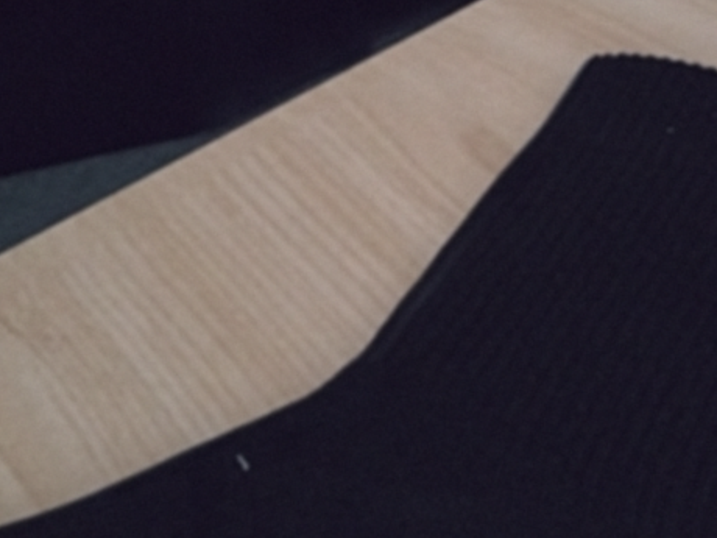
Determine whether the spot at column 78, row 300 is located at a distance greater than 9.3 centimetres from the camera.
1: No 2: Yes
2
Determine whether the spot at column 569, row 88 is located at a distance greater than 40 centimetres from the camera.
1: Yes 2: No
2
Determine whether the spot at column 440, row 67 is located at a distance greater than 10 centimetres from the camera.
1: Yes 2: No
1
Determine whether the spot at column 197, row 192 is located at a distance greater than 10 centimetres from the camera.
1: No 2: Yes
2
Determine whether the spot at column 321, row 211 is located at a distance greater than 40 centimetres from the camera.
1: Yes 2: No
2
